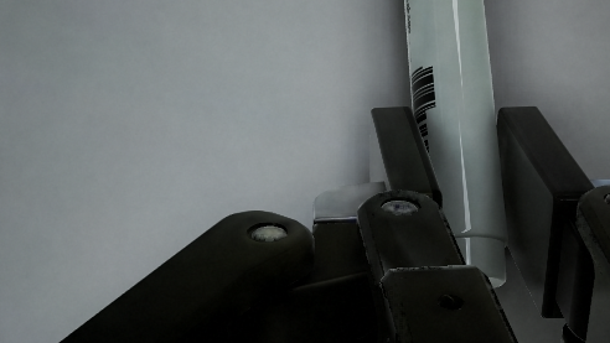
Input: Need depth of pixel 26,277 from the camera.
Output: Around 17.8 cm.
Input: Range to pixel 252,95?
Output: That's 19.0 cm.
Input: Which is further off, pixel 273,280 or pixel 143,242?
Output: Pixel 143,242, by depth.
Input: What's the spatial distance between pixel 143,242 and pixel 305,119?
Output: Straight line: 4.0 cm.
Input: How far does the camera sit from pixel 526,1?
Output: Maybe 19.7 cm.
